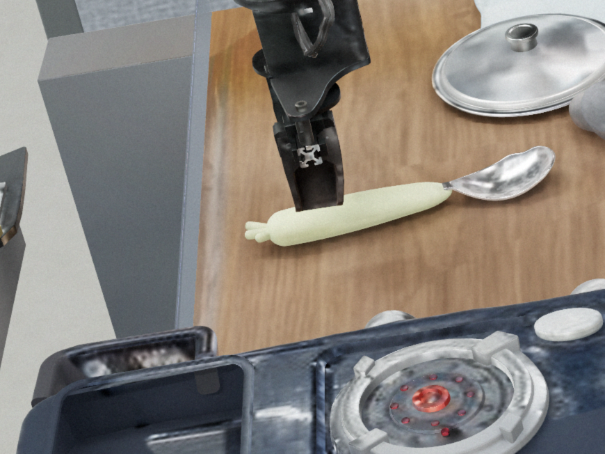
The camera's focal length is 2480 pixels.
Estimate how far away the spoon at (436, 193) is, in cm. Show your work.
Real size ~ 14.5 cm
Endpoints: (255, 239), (553, 164)
Apparent size = sqrt((553 - 255)**2 + (239 - 164)**2) = 307 px
Depth = focal length * real size / apparent size = 2480 * 14.5 / 307 = 117.1 cm
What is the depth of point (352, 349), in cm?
102.2
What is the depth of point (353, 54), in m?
1.117
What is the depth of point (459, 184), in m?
1.177
